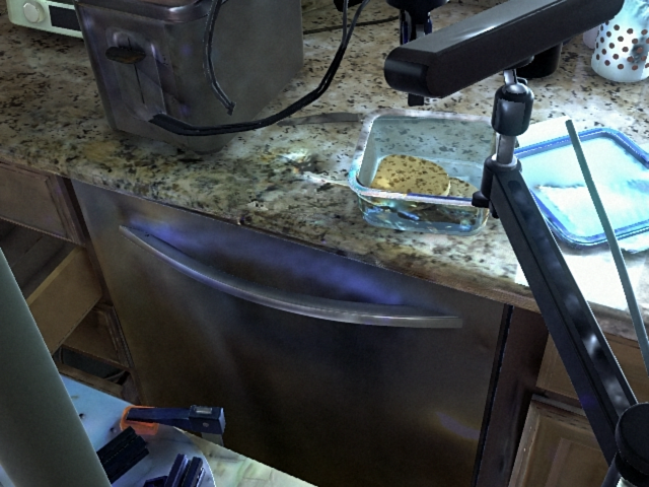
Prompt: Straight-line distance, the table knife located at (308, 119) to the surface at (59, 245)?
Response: 56.4 cm.

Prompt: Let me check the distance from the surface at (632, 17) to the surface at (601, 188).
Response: 26.5 cm.

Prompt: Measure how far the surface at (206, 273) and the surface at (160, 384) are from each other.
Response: 42.4 cm.

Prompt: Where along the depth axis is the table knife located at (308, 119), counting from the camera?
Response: 99.6 cm.

